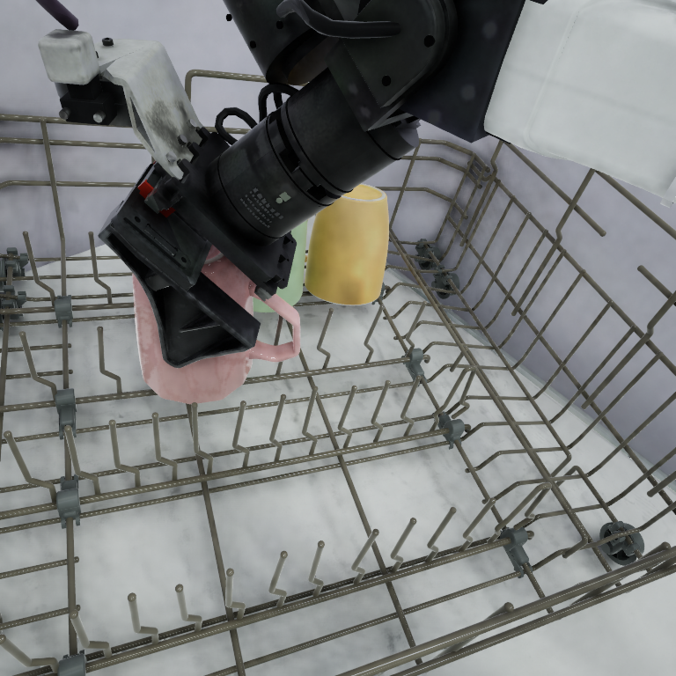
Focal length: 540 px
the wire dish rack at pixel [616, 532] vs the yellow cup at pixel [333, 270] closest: the wire dish rack
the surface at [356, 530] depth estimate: 0.436 meters
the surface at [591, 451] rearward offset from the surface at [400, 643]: 0.162 meters
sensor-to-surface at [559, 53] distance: 0.176 meters
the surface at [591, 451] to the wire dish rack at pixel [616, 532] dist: 0.127 meters
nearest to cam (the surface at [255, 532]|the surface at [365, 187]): the surface at [255, 532]
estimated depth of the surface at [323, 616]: 0.387 meters
